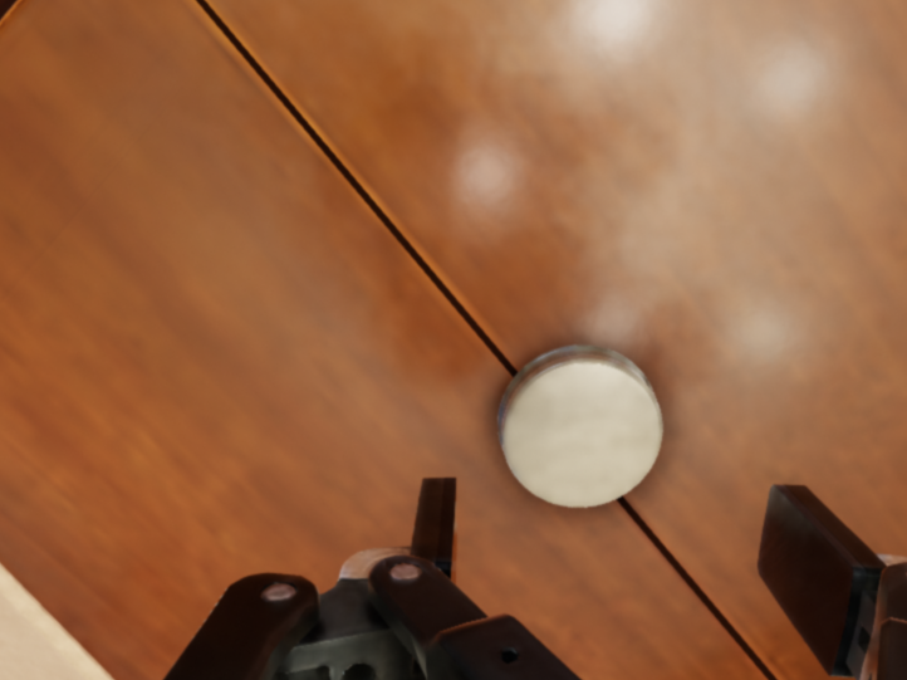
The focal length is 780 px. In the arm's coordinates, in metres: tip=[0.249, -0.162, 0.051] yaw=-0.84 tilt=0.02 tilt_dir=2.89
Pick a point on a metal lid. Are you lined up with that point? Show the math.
Metal lid: at (583, 445)
Going straight down, the gripper lands at: (577, 443)
Offset right in the picture ≈ 0.001 m
Offset up in the picture ≈ -0.001 m
Picture right, in the arm's axes = (cos(yaw), sin(yaw)) = (cos(-0.84), sin(-0.84)) = (0.667, -0.745)
Picture up, in the arm's axes = (-sin(yaw), cos(yaw)) = (0.745, 0.667)
Move = offset right * picture right + offset up * picture up = 0.001 * (0.667, -0.745) + (-0.001) * (0.745, 0.667) = (0.000, -0.001) m
New position = tip + move = (0.249, -0.162) + (0.000, -0.001) = (0.249, -0.163) m
Length of the move = sqrt(0.000^2 + (-0.001)^2) = 0.001 m
Lined up (within 0.02 m)? 0.001 < 0.02, so yes
